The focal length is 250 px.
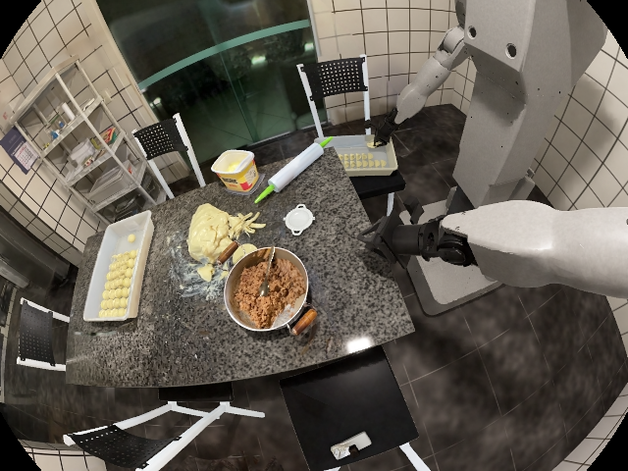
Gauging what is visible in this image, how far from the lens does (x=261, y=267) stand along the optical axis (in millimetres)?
565

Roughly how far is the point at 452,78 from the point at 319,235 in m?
2.39

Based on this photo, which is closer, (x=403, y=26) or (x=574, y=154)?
(x=574, y=154)

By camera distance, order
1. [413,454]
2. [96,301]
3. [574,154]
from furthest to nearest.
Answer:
[574,154]
[96,301]
[413,454]

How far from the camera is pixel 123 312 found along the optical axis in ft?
1.91

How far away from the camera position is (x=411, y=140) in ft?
5.98

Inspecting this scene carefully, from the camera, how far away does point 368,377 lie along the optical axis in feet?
2.27

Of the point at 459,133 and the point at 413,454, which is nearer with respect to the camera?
the point at 413,454

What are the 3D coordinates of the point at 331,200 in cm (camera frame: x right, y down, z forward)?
(4.9, -9.9, 69.7)

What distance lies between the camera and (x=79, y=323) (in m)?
0.60

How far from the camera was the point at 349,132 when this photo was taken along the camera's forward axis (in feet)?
6.51

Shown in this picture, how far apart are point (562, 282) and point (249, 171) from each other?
78.0 cm

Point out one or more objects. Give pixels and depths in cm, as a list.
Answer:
- chair (324, 396): 67.7 cm
- metal pot (241, 263): 54.9 cm
- brown minced meat filling (268, 307): 51.3 cm
- white tray (116, 238): 77.1 cm

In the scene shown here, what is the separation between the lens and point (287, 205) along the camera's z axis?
714 millimetres

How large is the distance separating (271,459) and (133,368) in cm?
83.5

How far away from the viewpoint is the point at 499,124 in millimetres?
442

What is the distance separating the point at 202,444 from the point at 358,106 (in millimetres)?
2694

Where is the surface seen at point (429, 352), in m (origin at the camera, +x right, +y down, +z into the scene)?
(0.556, 0.565, 1.016)
